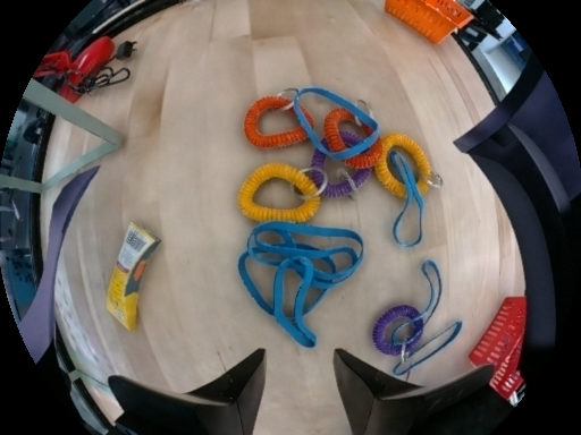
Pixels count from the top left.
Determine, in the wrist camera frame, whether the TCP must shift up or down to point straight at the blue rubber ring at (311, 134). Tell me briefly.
Up in the wrist-cam view.
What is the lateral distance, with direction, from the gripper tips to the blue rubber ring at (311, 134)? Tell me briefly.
0.009 m right or so.
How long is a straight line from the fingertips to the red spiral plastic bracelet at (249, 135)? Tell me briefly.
I'd put it at 0.145 m.
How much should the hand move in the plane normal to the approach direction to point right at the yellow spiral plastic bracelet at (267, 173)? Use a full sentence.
It's 0.020 m left and 0.108 m up in the gripper's frame.
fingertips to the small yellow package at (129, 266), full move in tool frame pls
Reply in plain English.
0.126 m left, 0.041 m up and 0.023 m forward in the hand's frame.
